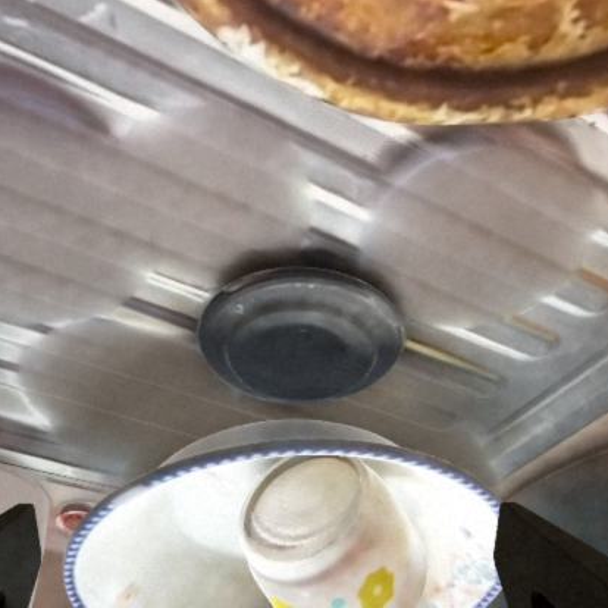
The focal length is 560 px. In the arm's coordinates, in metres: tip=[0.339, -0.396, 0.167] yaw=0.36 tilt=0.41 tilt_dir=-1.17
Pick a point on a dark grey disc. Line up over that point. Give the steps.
Dark grey disc: at (350, 319)
Spot straight below the gripper: (255, 186)
Offset right in the image: about 0.035 m
Offset up in the image: about -0.051 m
Image right, in the arm's axes = (cos(yaw), sin(yaw)) = (cos(0.36), sin(0.36)) = (0.936, 0.352)
Image up, in the arm's axes = (-sin(yaw), cos(yaw)) = (-0.352, 0.936)
Move = offset right * image right + offset up * image up = 0.035 * (0.936, 0.352) + (-0.051) * (-0.352, 0.936) = (0.051, -0.035) m
Goal = tip + move = (0.339, -0.396) + (0.051, -0.035) = (0.390, -0.431) m
Distance to move = sqrt(0.051^2 + (-0.035)^2) = 0.062 m
Lined up before the move (within 0.02 m)? 0.062 >= 0.02, so no
